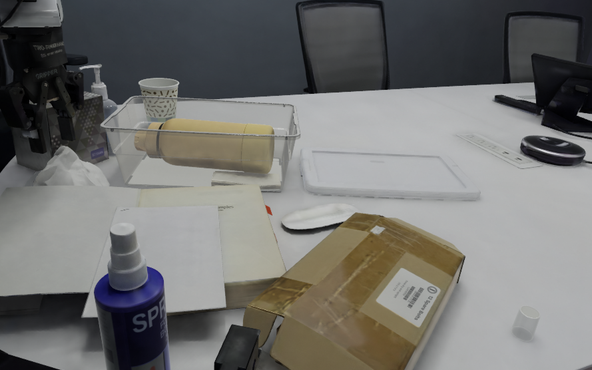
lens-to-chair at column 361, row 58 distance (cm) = 194.9
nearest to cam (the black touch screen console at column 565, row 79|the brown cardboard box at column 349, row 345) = brown cardboard box
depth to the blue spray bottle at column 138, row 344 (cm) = 34.2
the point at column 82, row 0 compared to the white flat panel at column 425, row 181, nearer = white flat panel at column 425, row 181
